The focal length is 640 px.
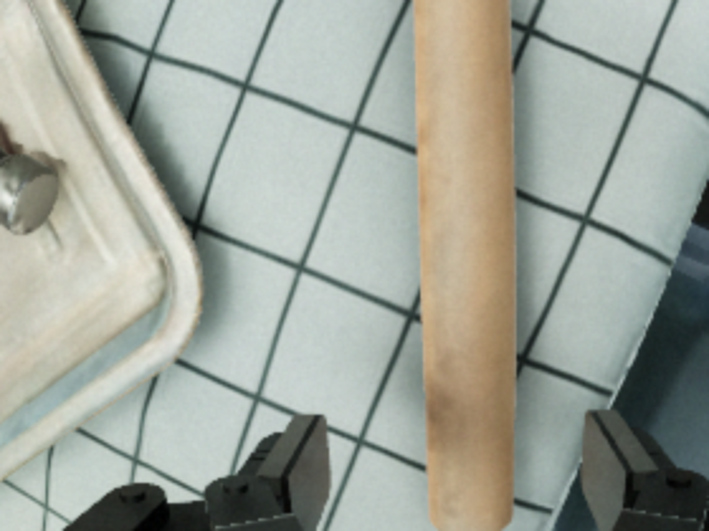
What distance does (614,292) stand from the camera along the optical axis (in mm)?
184

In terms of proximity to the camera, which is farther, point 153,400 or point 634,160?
point 153,400

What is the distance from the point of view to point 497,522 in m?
0.180

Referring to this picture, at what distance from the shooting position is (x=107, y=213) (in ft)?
0.686

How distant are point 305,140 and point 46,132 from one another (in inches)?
3.83

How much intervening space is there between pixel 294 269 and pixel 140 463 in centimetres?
9.9

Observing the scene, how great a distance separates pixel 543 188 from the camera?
183mm

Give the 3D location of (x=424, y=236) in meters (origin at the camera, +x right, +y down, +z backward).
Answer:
(0.019, -0.008, -0.176)

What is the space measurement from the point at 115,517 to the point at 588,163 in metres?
0.156

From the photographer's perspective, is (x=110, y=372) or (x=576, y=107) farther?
(x=110, y=372)

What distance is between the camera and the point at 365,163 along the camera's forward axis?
0.192m

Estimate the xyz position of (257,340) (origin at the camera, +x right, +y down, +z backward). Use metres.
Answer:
(-0.032, 0.024, -0.207)

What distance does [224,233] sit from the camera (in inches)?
8.03

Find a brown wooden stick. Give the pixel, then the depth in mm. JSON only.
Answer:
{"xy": [469, 135], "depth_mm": 163}

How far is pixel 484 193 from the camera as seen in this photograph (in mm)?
165

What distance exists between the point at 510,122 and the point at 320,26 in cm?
6.8

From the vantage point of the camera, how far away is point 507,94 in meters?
0.166
